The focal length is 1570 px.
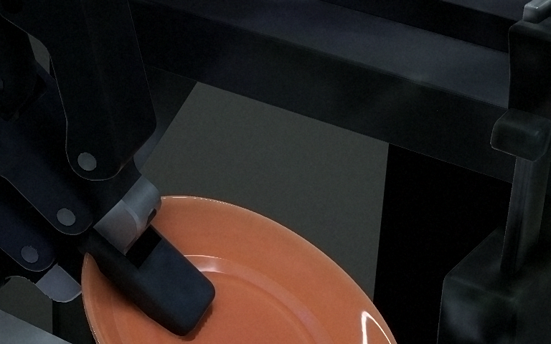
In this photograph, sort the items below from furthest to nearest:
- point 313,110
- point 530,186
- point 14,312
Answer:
point 14,312 > point 313,110 > point 530,186

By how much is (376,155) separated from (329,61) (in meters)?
1.618

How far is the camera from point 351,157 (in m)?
2.129

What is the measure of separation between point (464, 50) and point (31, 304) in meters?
1.295

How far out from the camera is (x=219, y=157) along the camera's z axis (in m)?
2.108

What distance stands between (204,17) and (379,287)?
8.33 inches

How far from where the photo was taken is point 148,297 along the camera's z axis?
411mm

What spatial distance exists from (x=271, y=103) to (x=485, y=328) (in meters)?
0.113

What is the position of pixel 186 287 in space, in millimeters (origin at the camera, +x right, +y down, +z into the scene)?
(-24, 31, 421)

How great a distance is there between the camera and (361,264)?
1884mm

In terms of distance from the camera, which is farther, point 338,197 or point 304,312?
point 338,197

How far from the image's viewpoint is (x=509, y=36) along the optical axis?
45.4cm

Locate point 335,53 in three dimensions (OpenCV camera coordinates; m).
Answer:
(0.020, -0.040, 0.524)

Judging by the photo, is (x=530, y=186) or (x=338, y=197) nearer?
(x=530, y=186)

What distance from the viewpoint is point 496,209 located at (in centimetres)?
66.3

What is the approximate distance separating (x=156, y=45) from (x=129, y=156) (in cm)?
17.0

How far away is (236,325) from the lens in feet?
1.408

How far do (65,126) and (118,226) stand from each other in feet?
0.101

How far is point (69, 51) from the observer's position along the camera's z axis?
38.1cm

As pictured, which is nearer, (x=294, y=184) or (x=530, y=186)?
(x=530, y=186)

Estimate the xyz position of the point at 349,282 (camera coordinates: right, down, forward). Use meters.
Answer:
(0.022, 0.032, 0.458)

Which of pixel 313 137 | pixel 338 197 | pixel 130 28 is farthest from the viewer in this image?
pixel 313 137

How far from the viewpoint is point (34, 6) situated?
0.378 meters
